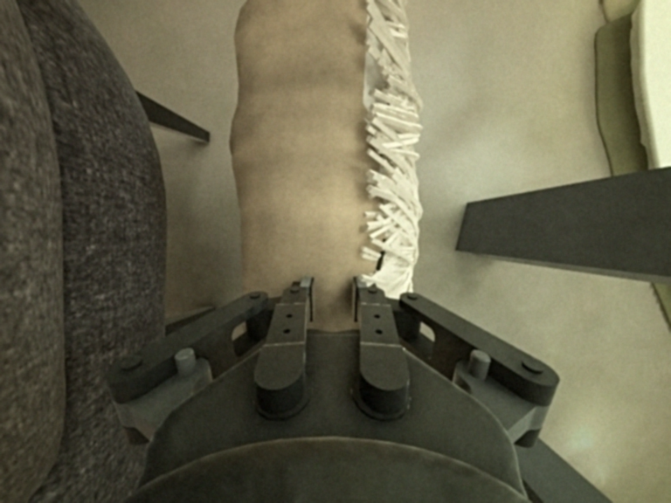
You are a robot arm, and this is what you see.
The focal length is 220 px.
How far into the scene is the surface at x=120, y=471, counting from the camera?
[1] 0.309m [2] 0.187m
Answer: [2]
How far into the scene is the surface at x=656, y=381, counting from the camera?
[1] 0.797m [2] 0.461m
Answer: [1]
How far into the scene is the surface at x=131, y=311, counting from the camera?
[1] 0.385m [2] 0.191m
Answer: [2]
